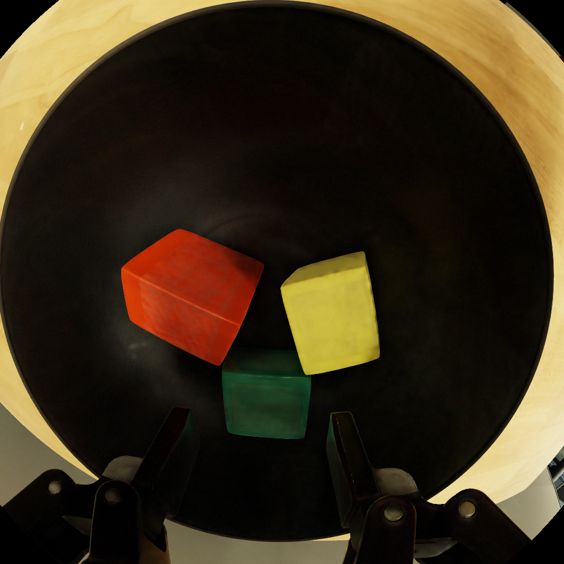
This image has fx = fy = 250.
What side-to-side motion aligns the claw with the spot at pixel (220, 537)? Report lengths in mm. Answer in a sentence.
The side offset from the fingertips to the spot at pixel (220, 537) works out to 66mm left.
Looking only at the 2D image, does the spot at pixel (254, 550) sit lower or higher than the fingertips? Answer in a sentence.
The spot at pixel (254, 550) is lower in the 2D image.
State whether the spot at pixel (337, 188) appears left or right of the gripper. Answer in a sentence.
For alignment with the spot at pixel (337, 188), the direction of travel is right.
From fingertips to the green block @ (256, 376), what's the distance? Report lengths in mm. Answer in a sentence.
Right now, the green block @ (256, 376) is 20mm from the gripper tips.
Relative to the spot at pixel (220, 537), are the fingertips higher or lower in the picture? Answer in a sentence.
The fingertips are higher in the picture.
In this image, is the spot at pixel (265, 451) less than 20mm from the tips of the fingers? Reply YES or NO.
NO
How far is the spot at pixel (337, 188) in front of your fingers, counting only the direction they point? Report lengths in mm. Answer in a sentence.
The approach depth from the fingertips to the spot at pixel (337, 188) is about 25mm.
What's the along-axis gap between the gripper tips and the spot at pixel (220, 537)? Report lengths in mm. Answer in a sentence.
Depth-wise, along the approach, the spot at pixel (220, 537) lies in front of the fingers by 37mm.
